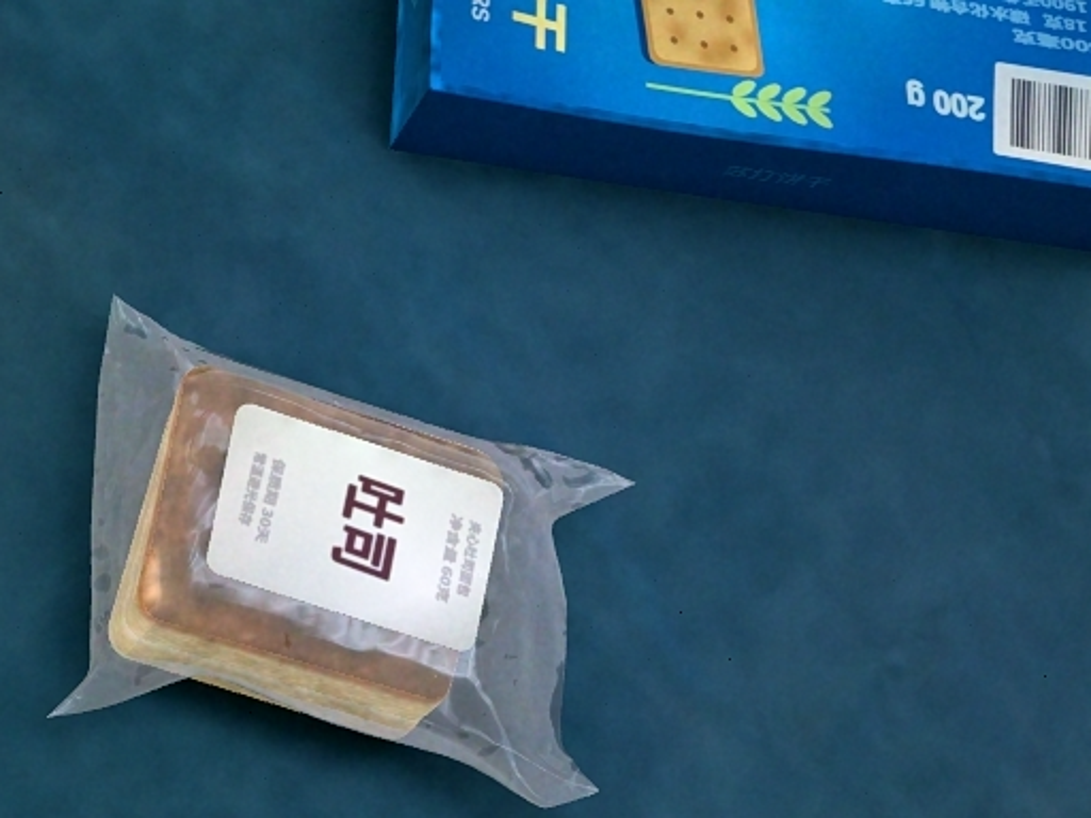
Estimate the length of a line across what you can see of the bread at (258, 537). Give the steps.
Physical size ~ 12.5 cm
Edge pixels: (92, 507), (564, 593)
Size in the image = sqrt((564 - 92)**2 + (593 - 507)**2) = 480 px
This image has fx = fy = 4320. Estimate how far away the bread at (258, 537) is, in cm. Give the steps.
Depth = focal length * physical size / size in the image = 4320 * 12.5 / 480 = 112.5 cm
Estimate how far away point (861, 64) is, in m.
1.194
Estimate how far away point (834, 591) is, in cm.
119.3
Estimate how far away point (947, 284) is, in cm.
123.3
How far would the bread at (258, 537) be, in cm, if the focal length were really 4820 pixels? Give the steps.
Depth = focal length * physical size / size in the image = 4820 * 12.5 / 480 = 125.5 cm
